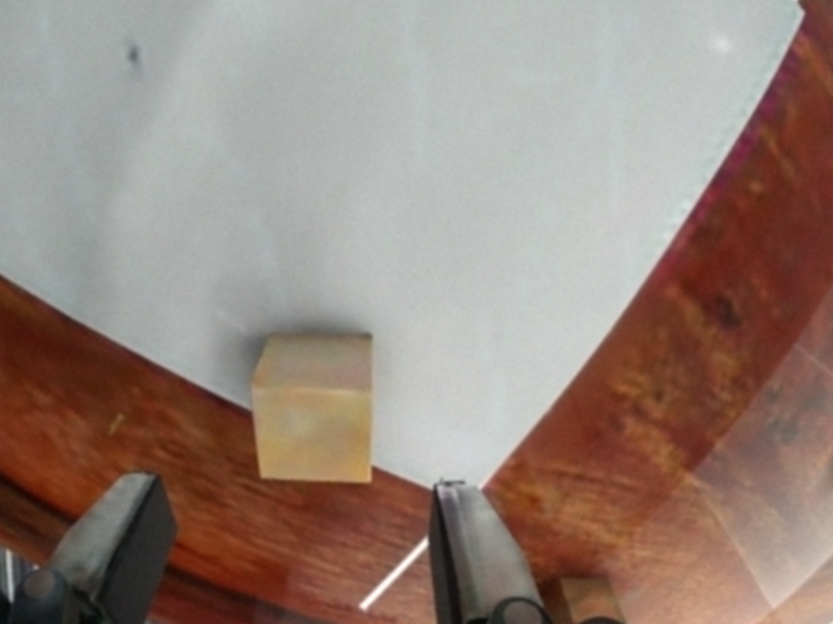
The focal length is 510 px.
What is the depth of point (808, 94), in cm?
11.1
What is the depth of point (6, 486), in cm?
17.9
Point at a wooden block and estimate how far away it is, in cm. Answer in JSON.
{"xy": [318, 420], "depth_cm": 12.2}
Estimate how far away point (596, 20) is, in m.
0.109
